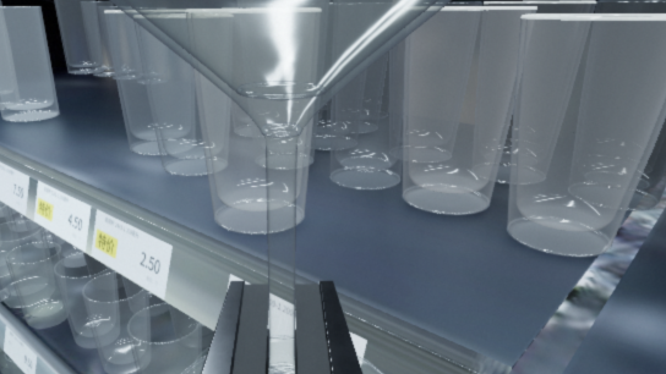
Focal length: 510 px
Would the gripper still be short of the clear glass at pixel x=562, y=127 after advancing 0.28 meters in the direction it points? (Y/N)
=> N
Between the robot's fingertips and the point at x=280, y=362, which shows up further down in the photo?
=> the point at x=280, y=362
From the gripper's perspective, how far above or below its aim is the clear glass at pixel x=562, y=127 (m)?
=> 0.032 meters up
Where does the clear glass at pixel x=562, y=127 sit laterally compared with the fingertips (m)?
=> 0.144 meters to the right
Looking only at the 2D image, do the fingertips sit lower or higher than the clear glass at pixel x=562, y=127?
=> lower
